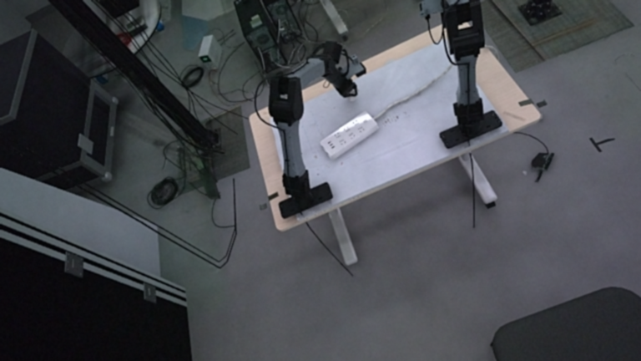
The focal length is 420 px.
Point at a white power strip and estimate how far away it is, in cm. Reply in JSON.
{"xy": [351, 136], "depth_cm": 157.3}
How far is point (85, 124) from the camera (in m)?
2.752
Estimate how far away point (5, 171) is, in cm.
191.6
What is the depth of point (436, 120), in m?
1.523
